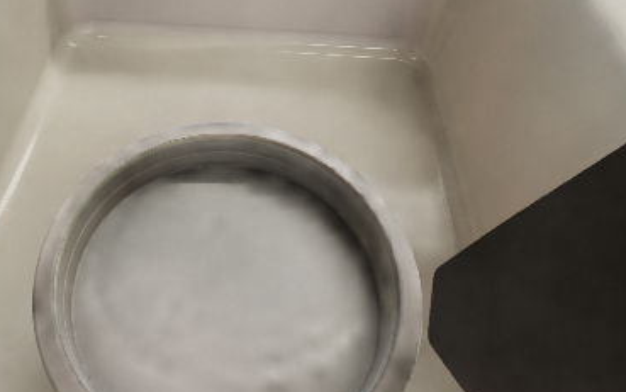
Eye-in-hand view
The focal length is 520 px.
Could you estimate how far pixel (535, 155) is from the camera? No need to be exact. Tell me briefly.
Maybe 6 inches.

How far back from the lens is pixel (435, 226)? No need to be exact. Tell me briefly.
Roughly 7 inches.

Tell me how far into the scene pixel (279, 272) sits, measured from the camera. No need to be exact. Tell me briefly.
Looks like 4 inches.

